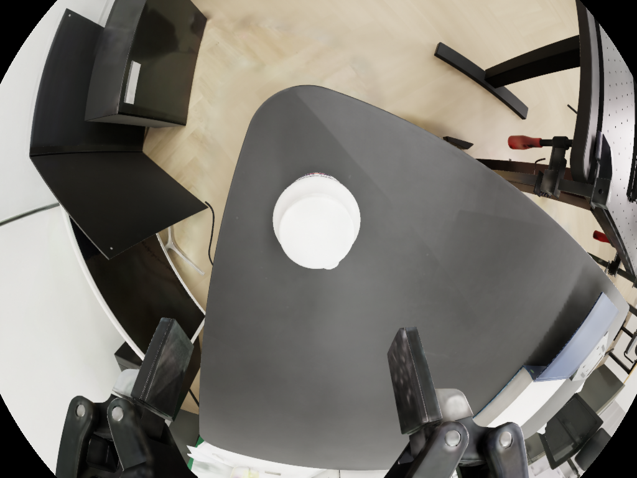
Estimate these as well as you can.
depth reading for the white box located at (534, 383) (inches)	11.0
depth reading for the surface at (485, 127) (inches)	33.3
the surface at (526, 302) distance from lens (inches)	10.4
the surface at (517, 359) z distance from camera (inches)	12.0
